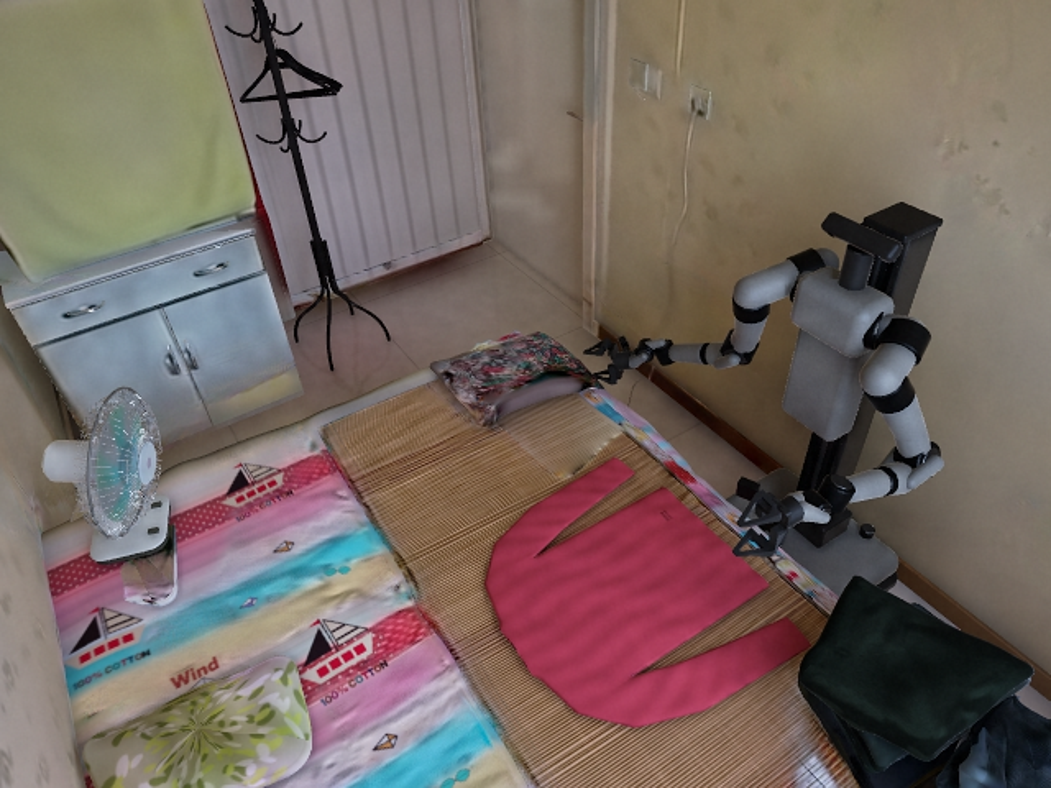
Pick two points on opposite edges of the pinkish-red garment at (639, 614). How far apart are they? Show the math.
Real size ~ 65.2 cm
Endpoints: (553, 492), (706, 709)
Apparent size = sqrt((706 - 553)**2 + (709 - 492)**2) = 266 px
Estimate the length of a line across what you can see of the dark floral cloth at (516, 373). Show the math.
Real size ~ 41.4 cm
Endpoints: (453, 395), (573, 354)
Apparent size = sqrt((573 - 453)**2 + (395 - 354)**2) = 127 px
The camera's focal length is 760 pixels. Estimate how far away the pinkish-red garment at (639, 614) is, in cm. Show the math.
Depth = focal length * real size / apparent size = 760 * 65.2 / 266 = 186.3 cm
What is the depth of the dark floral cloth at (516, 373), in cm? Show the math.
Depth = focal length * real size / apparent size = 760 * 41.4 / 127 = 247.7 cm
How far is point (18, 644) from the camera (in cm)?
146.3
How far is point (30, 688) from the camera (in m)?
1.419
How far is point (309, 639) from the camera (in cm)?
171.6
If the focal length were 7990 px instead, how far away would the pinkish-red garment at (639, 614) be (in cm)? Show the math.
Depth = focal length * real size / apparent size = 7990 * 65.2 / 266 = 1958.5 cm
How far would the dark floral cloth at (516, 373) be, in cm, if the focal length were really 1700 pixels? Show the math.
Depth = focal length * real size / apparent size = 1700 * 41.4 / 127 = 554.2 cm
